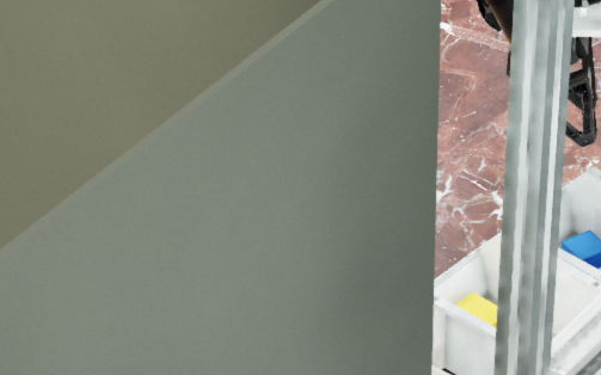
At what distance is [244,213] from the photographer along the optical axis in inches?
87.01

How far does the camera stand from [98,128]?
8.457 feet

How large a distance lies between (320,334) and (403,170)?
116 millimetres

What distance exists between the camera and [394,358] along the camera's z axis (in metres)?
2.45

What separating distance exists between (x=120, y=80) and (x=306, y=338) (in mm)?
290

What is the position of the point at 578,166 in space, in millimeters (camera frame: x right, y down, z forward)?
(262, -20, 3526)

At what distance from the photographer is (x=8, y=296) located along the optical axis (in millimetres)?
2035

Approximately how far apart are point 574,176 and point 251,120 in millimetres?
1370

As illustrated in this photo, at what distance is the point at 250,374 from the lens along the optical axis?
7.522 feet

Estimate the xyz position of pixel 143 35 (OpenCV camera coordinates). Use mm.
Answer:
(-104, -101, 2495)

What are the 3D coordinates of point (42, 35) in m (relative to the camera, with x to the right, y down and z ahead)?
(-0.176, -0.104, 2.563)

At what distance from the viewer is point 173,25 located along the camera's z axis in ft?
8.11

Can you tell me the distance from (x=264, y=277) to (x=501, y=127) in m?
1.33

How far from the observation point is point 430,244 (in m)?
2.42

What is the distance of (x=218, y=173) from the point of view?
216.7 centimetres

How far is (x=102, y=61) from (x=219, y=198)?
38.0cm

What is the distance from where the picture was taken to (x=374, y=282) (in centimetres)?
238.1
